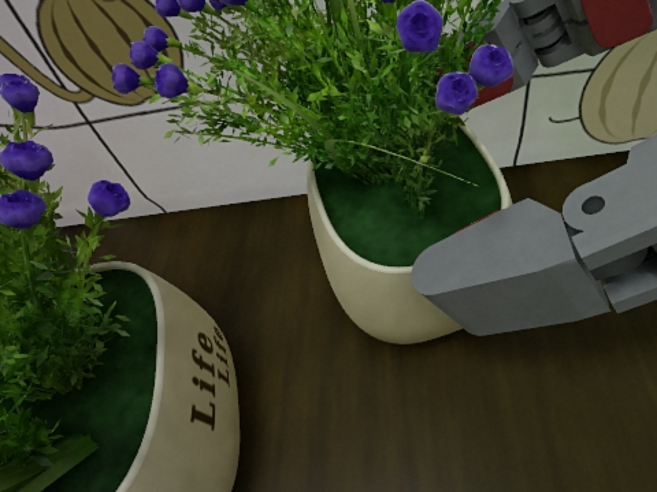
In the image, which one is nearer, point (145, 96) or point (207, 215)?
point (145, 96)

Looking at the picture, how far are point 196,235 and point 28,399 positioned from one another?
14.3 cm

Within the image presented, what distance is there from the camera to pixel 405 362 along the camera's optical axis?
21.6cm

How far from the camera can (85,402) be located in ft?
0.555

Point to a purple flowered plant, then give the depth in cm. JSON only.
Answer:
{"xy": [400, 192], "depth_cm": 19.6}

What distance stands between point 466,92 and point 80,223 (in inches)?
12.29

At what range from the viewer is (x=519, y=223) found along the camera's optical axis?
13.1cm

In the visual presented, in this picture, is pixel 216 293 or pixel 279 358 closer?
pixel 279 358

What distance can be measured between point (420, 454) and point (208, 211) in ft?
0.663

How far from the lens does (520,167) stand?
0.273 m

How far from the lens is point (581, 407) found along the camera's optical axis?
0.606 ft

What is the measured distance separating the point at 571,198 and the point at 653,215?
0.022 metres

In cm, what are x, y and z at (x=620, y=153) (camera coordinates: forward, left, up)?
(26.2, -17.6, 5.6)

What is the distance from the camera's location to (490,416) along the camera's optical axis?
0.192m

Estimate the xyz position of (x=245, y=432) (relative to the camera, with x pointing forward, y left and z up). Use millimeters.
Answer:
(215, 37, -85)

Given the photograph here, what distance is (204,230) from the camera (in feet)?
0.990

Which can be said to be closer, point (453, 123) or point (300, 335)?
point (453, 123)

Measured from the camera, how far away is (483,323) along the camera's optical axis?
0.151m
